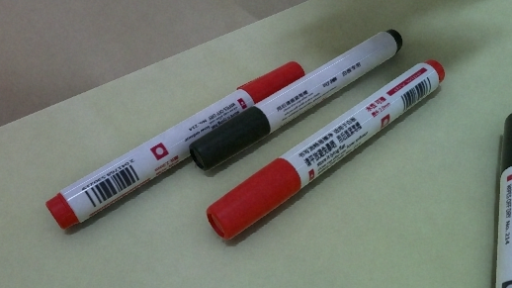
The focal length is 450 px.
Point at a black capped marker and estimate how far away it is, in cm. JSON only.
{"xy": [349, 69], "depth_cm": 23.3}
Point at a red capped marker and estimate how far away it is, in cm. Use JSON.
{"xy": [377, 105], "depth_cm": 20.0}
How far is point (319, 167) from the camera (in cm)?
18.1
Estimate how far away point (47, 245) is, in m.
0.18
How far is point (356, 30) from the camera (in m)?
0.29
